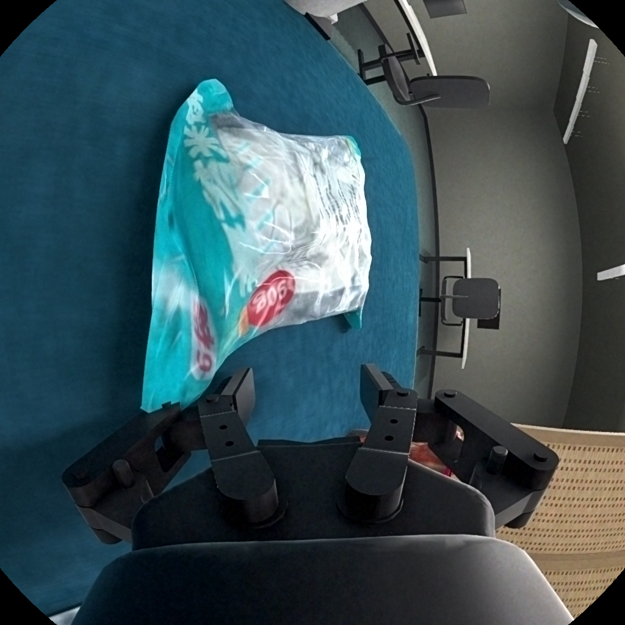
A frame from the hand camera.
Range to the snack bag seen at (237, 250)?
10.9 cm

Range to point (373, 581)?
1.4 cm

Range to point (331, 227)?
14.8 cm

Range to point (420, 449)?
22.4 cm

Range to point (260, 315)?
12.6 cm

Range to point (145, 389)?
8.5 cm

